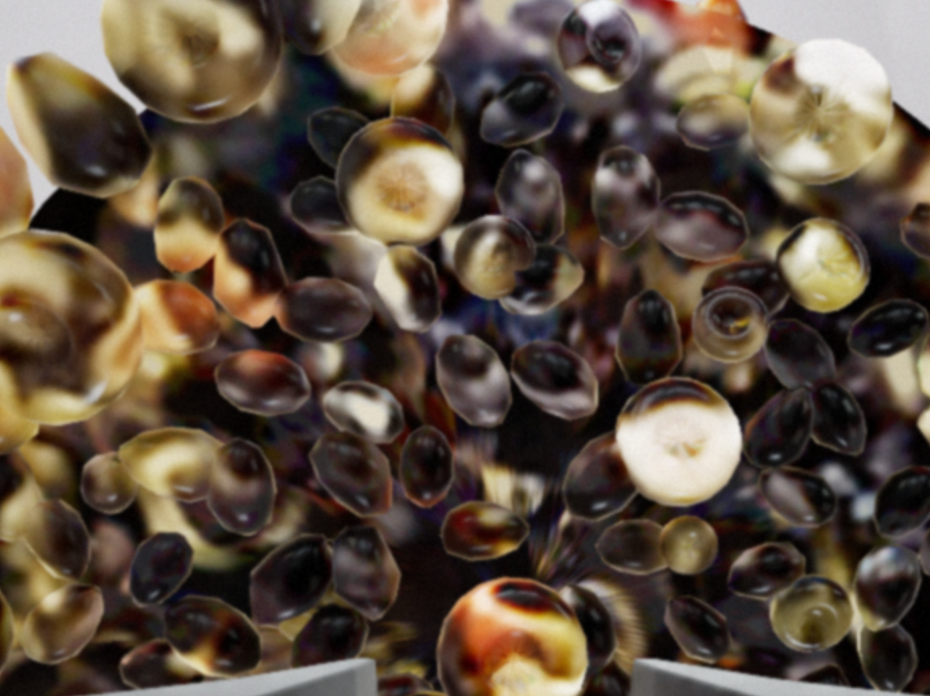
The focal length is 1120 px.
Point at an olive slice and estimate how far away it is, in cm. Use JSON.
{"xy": [504, 656], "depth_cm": 13.1}
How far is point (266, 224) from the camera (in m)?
0.15
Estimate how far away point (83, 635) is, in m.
0.14
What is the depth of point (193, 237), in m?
0.14
